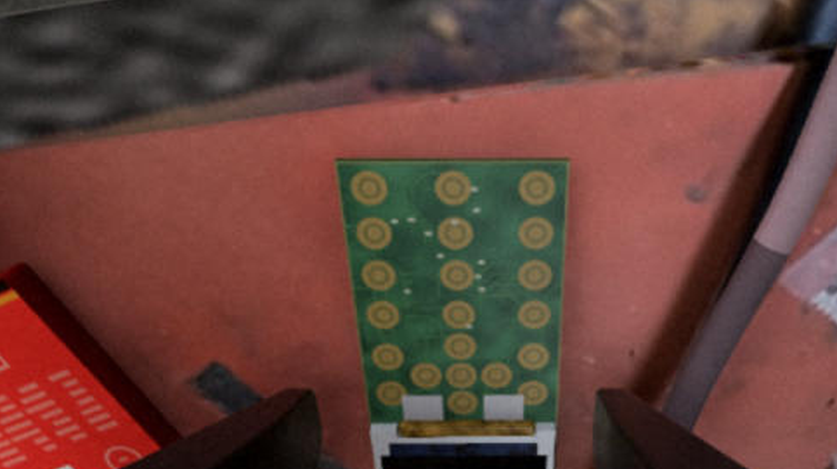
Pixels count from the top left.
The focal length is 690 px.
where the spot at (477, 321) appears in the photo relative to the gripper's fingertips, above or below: above
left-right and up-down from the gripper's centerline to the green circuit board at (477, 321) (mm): 3 right, 7 up
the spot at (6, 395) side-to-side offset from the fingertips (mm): 74 left
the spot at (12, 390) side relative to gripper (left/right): left
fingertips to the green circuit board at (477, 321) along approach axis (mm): 13
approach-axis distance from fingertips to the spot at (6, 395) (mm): 9
